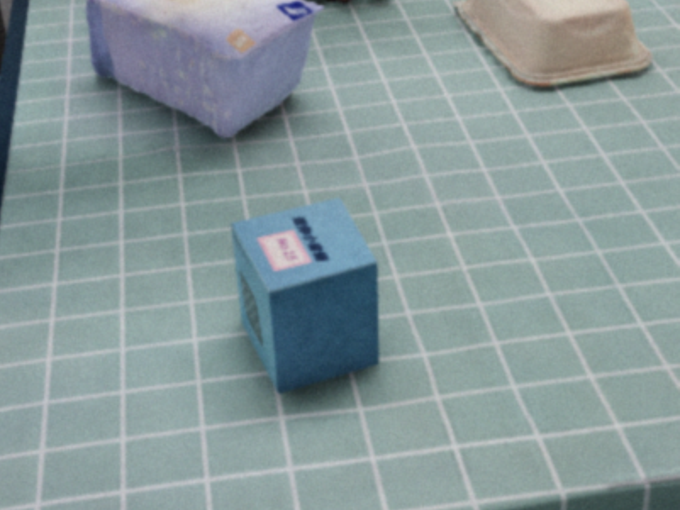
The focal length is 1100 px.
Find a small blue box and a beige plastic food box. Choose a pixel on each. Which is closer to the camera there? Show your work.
Small blue box: at (311, 293), depth: about 64.6 cm
Beige plastic food box: at (523, 9), depth: about 97.8 cm
Compare the depths: 64.6 < 97.8
Closer to the camera: small blue box
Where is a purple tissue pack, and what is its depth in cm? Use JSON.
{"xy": [209, 36], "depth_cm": 87.7}
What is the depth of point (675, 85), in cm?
94.6
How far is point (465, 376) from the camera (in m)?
0.681
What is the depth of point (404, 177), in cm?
86.2
